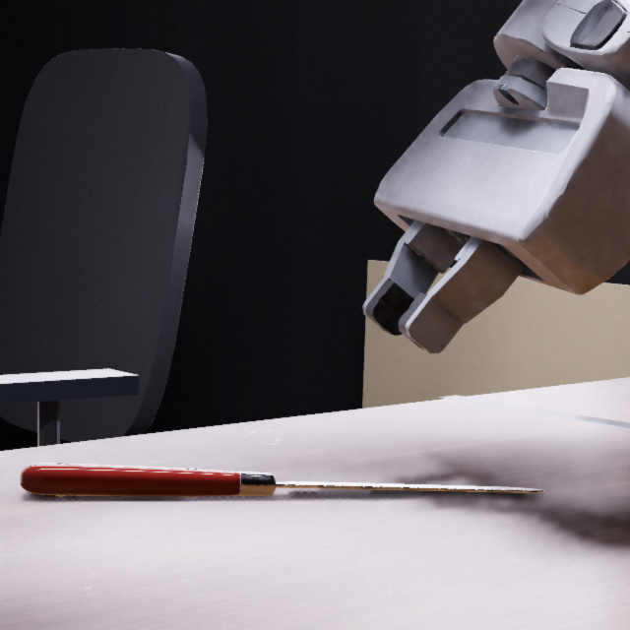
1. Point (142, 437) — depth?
Around 93.3cm.
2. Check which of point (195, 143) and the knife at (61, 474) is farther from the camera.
I'd go with point (195, 143).
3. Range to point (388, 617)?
60.8cm or so.
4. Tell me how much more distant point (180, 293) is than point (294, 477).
181.7cm farther.
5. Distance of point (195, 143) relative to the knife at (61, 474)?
That's roughly 190.4cm.
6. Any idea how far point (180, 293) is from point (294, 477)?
182.7cm
